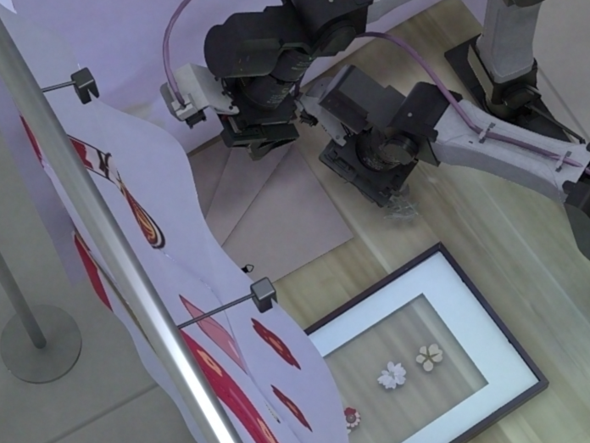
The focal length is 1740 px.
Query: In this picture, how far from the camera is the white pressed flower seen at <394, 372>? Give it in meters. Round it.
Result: 2.2
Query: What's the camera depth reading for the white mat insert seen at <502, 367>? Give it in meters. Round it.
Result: 2.2
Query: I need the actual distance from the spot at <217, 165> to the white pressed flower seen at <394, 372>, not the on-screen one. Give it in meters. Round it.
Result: 0.4
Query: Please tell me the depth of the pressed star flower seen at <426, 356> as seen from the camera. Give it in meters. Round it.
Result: 2.2
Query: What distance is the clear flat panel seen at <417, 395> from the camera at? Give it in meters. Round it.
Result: 2.1
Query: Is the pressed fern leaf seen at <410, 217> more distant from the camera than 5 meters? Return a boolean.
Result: False
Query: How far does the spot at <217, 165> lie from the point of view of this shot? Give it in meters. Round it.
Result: 2.3
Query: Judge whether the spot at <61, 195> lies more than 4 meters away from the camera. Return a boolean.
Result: False
